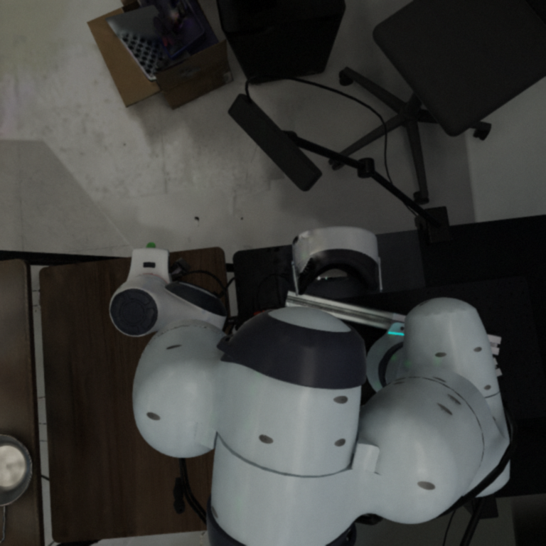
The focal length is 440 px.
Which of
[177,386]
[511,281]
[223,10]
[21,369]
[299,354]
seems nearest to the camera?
[299,354]

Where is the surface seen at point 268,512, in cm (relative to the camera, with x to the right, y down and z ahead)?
(-0.3, 17.0, 31.3)

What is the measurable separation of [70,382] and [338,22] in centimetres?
138.3

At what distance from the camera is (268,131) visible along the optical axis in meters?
0.64

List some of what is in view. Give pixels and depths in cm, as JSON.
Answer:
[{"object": "headset", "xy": [348, 244], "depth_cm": 85.3}]

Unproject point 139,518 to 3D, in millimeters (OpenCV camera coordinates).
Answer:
(-298, 548, 987)

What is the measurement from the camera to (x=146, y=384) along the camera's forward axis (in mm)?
375

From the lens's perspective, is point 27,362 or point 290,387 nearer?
point 290,387

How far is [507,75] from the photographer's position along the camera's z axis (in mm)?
1277

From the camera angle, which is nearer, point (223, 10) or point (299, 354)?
point (299, 354)

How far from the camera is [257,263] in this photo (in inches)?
40.36

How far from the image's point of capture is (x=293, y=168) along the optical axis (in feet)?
2.09

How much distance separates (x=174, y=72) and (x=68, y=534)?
57.18 inches

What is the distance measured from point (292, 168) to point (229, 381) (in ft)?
1.25

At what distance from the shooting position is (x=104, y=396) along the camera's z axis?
1.02m

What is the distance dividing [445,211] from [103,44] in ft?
4.81

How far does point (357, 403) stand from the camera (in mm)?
339

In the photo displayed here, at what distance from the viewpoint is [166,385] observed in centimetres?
36.8
